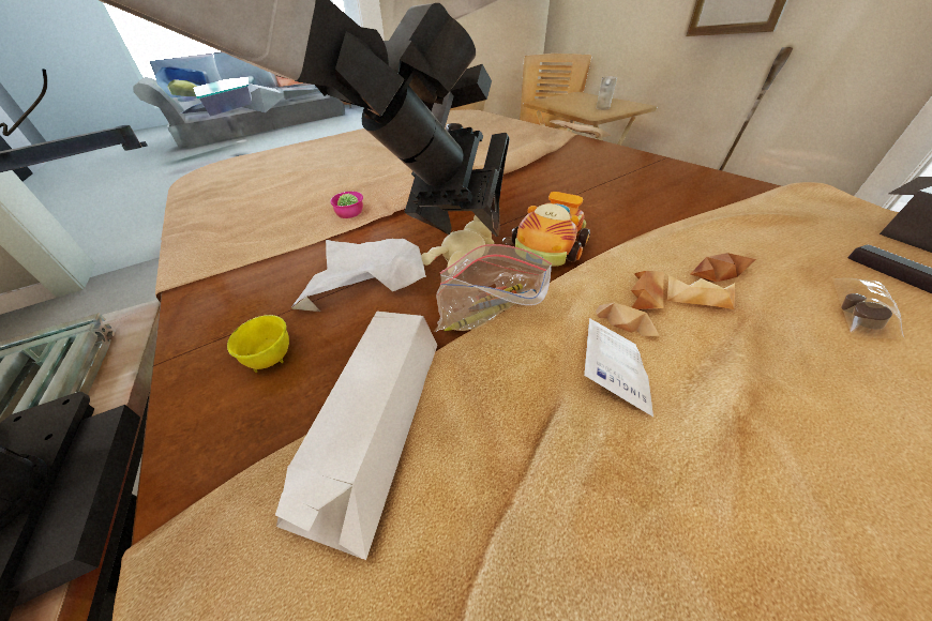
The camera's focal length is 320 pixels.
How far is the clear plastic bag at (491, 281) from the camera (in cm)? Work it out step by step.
Physical size ≈ 13.4 cm
Opposite edges: (437, 303), (545, 260)
Apparent size = √((545 − 437)² + (303 − 260)²) = 116 px
Depth = focal length × physical size / apparent size = 320 × 13.4 / 116 = 37.0 cm
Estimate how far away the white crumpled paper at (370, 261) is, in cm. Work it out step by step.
Physical size ≈ 16.0 cm
Opposite edges: (311, 278), (419, 249)
Apparent size = √((419 − 311)² + (278 − 249)²) = 112 px
Depth = focal length × physical size / apparent size = 320 × 16.0 / 112 = 45.7 cm
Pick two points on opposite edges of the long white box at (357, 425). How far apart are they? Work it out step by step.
Physical size ≈ 7.4 cm
Opposite edges: (319, 413), (404, 441)
Apparent size = √((404 − 319)² + (441 − 413)²) = 89 px
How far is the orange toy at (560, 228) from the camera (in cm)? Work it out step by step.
Physical size ≈ 9.8 cm
Opposite edges: (528, 211), (587, 243)
Apparent size = √((587 − 528)² + (243 − 211)²) = 67 px
Depth = focal length × physical size / apparent size = 320 × 9.8 / 67 = 46.8 cm
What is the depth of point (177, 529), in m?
0.243
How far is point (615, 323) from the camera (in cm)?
34.9
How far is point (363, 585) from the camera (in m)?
0.207
